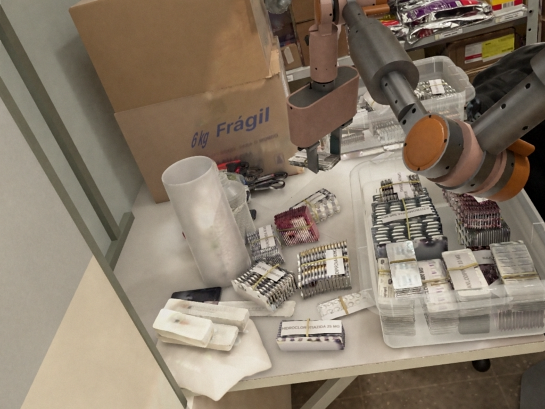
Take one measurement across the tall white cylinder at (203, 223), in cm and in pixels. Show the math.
Real span ≈ 9.1 cm
Edges: (183, 232), (232, 212)
Span in the image = √((232 − 183)² + (232 − 212)²) = 53 px
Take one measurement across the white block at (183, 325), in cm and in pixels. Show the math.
Real span ≈ 3.9 cm
Edges: (180, 340), (186, 314)
Span in the image = √((186 − 180)² + (340 − 314)²) = 27 px
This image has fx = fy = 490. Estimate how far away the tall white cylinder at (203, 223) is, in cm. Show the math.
Depth = focal length × real span / span in the image = 490 × 9.1 / 53 = 84.1 cm
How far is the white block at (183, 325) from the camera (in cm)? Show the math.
Depth = focal length × real span / span in the image = 490 × 3.9 / 27 = 70.8 cm
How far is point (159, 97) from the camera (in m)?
1.059
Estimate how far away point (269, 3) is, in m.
1.121
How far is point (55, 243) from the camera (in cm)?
48.3
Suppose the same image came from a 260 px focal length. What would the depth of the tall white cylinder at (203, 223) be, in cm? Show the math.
Depth = focal length × real span / span in the image = 260 × 9.1 / 53 = 44.6 cm
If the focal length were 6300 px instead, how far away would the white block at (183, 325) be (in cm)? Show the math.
Depth = focal length × real span / span in the image = 6300 × 3.9 / 27 = 910.0 cm
